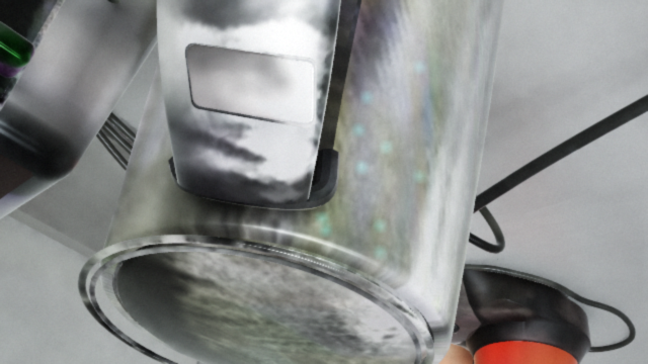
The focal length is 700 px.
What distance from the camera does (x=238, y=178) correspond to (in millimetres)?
167

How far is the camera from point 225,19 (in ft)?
0.495

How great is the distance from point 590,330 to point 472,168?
560mm

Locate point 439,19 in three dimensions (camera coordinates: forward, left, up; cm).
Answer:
(23.2, -3.9, 5.4)

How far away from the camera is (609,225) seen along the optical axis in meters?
0.570

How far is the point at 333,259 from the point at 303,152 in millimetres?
35

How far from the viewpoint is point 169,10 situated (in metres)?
0.154

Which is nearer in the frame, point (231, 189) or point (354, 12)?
point (231, 189)

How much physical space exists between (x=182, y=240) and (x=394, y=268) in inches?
2.22

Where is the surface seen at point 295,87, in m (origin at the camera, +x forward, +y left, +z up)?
(0.150, 0.006, 0.020)

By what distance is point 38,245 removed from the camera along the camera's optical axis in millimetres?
533

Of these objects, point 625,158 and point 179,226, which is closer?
point 179,226

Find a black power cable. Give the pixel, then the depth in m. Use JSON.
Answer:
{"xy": [570, 148], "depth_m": 0.404}

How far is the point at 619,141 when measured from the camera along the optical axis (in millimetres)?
487

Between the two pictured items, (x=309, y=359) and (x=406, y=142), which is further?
(x=309, y=359)

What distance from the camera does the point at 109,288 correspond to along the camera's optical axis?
0.739 ft

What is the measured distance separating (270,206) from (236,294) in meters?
0.036

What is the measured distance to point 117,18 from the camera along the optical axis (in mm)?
351
